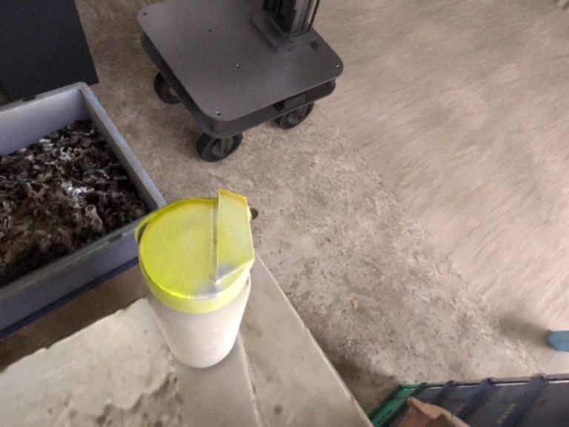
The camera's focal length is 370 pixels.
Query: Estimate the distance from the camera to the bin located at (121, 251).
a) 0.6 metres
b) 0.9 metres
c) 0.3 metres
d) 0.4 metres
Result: a) 0.6 metres
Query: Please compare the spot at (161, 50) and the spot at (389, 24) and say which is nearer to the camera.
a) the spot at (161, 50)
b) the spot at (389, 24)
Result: a) the spot at (161, 50)
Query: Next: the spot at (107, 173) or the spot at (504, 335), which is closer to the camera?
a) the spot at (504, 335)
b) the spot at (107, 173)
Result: b) the spot at (107, 173)
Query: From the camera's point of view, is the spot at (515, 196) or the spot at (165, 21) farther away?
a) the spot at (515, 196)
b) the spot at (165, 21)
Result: a) the spot at (515, 196)
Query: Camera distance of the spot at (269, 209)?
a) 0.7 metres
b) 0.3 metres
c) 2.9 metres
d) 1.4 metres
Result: d) 1.4 metres
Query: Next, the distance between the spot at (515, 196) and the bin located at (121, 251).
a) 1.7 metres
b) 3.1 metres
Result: a) 1.7 metres
